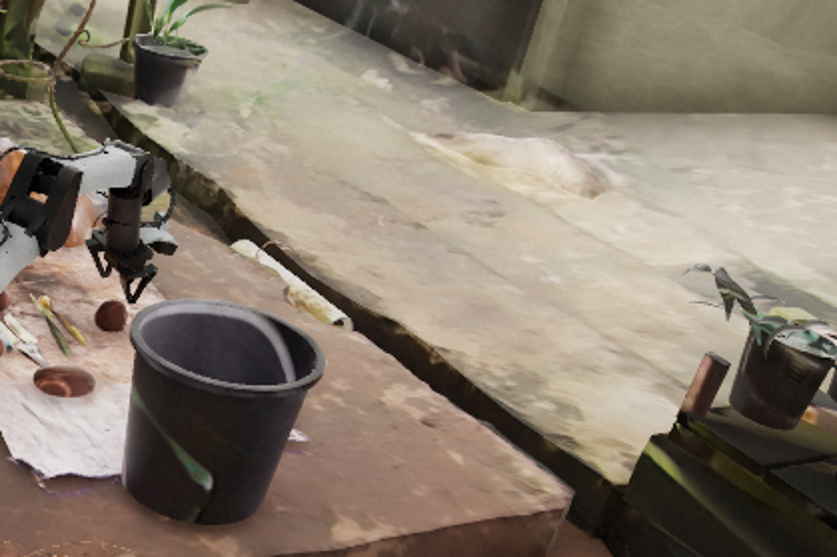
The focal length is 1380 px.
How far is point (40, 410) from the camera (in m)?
2.10
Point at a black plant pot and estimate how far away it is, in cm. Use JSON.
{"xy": [224, 424], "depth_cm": 183.4}
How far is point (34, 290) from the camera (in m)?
2.48
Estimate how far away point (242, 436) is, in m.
1.85
